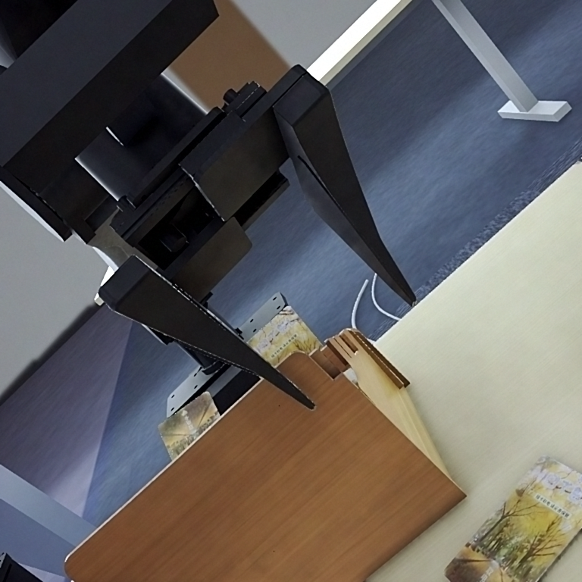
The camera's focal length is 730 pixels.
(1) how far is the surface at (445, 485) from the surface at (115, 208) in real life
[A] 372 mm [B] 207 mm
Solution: A
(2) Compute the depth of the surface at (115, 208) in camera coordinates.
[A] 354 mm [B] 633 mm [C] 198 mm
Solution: B
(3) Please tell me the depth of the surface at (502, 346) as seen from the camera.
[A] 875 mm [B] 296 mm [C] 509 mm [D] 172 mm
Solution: C
